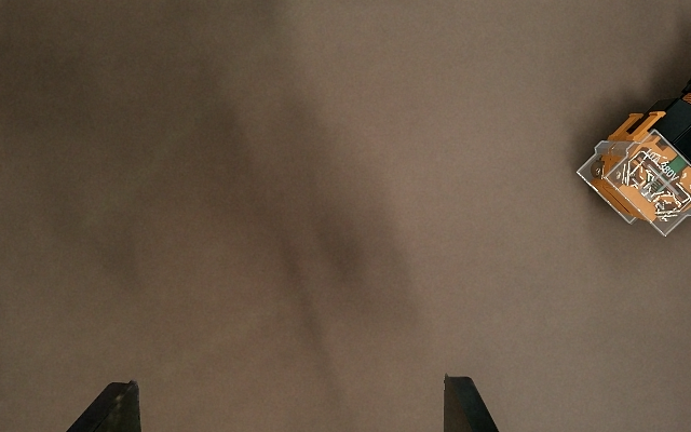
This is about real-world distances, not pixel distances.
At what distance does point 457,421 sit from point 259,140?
13.3 cm

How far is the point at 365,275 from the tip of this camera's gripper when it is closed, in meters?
0.07

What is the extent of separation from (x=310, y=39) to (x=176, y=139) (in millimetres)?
68

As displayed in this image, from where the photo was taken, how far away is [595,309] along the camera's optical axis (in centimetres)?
21.6

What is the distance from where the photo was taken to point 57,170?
21.4 centimetres

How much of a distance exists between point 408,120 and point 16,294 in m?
0.18

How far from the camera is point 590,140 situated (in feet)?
0.69

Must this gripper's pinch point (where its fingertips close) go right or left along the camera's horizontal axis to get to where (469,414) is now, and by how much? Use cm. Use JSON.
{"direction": "right", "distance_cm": 4.3}

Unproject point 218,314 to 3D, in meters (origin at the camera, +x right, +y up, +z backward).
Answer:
(-0.054, -0.042, -0.218)

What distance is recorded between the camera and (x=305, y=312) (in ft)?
0.71

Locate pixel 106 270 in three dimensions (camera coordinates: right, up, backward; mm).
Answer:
(-101, -23, -217)

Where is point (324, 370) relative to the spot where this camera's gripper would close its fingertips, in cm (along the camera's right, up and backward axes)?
(0.5, -1.1, -6.2)

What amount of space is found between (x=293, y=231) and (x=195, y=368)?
0.237 ft

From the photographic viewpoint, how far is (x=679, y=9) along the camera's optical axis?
0.21 m

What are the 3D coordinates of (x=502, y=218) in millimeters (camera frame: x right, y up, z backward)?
(65, -1, -214)

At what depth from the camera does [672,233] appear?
0.21 metres

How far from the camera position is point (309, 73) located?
21.0cm

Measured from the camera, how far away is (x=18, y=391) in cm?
22.2

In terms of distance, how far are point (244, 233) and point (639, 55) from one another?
17.6cm

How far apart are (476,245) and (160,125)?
140 millimetres

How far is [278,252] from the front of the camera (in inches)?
8.50

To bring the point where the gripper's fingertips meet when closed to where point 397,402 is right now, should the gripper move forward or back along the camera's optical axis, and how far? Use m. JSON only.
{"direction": "forward", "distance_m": 0.063}
